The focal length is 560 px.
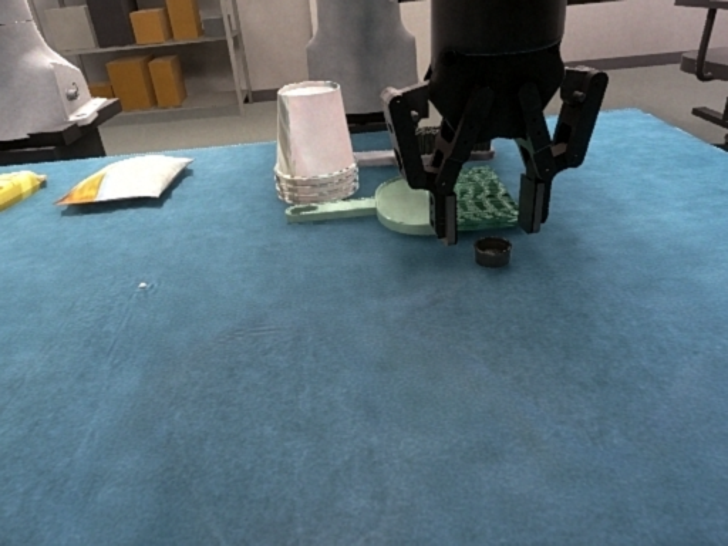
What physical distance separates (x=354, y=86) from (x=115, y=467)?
58.7cm

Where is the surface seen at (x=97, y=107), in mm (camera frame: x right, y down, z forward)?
(-416, -258, 871)

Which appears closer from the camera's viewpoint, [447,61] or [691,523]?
[691,523]

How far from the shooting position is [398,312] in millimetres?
345

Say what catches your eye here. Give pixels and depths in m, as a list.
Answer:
- dark grey cap (502, 255): 0.376 m
- yellow snack bag (29, 185): 0.591 m

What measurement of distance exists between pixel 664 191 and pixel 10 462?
1.628 ft

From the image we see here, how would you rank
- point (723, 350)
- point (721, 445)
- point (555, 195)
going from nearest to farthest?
point (721, 445)
point (723, 350)
point (555, 195)

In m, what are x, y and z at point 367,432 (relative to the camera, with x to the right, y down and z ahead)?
(0.002, 0.074, 0.259)

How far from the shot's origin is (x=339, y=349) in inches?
12.46

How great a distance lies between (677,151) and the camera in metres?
0.556

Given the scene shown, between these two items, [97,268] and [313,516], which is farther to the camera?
[97,268]

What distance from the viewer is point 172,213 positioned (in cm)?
51.5

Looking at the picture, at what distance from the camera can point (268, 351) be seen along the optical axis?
1.048 ft

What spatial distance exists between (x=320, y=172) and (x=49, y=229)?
252 millimetres

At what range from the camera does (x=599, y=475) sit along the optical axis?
229 mm

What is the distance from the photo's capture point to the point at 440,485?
23.0cm

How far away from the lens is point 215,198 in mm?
542

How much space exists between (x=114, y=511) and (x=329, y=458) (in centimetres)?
9.1
